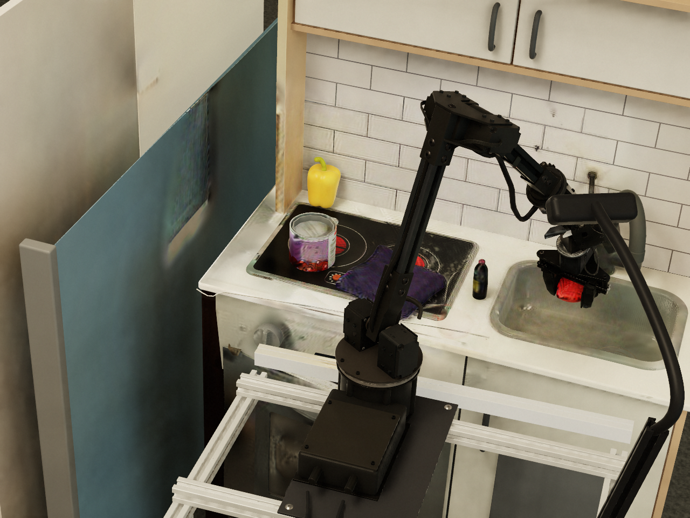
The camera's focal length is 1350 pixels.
Operator: Which one is farther, camera-wise: the point at (505, 120) or the point at (79, 109)?
Robot: point at (79, 109)
Operator: So how far away from us is the yellow bell pepper at (320, 189) in this picture? Use meters. Just the number.
Robot: 1.93
Operator: please estimate depth for the point at (424, 223)
Use meters. Just the number.
Robot: 1.45
